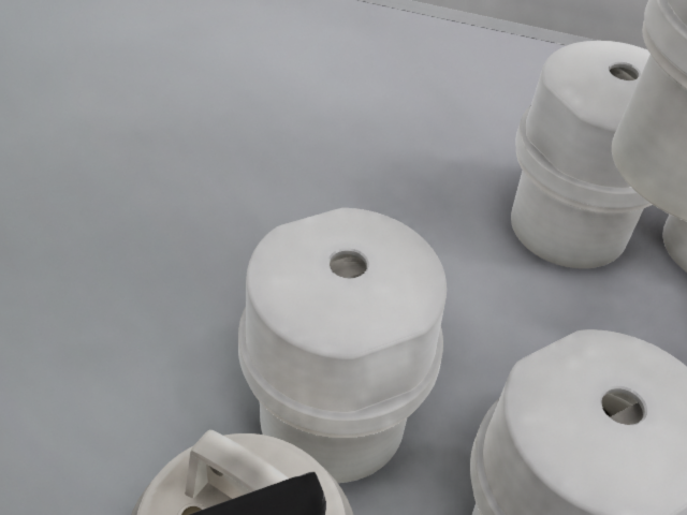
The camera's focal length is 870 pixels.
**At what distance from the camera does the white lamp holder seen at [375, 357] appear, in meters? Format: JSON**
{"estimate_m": 0.186}

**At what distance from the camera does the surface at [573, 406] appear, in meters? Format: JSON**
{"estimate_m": 0.173}

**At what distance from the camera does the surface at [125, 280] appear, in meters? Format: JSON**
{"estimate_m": 0.272}

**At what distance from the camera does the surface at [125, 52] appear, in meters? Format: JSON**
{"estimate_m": 0.356}

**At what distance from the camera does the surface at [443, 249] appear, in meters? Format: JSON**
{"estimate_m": 0.290}

